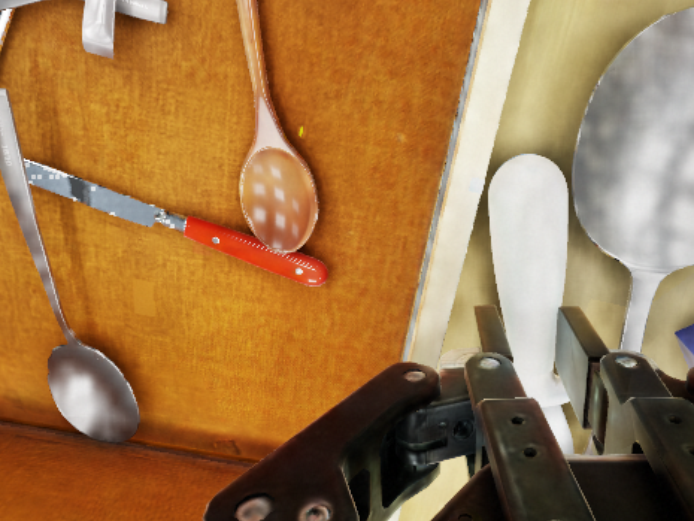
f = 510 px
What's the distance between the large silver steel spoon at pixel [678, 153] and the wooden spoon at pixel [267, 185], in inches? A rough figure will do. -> Roughly 8 inches.
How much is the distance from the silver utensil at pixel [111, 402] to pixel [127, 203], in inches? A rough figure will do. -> Roughly 6 inches.
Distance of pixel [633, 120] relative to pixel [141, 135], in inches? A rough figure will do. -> Roughly 10 inches.
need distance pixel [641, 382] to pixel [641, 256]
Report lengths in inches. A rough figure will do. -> Roughly 2 inches.
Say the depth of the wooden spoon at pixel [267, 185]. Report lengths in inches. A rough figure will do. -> Roughly 12 inches.
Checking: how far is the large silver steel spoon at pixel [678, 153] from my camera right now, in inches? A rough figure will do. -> Roughly 6 inches.
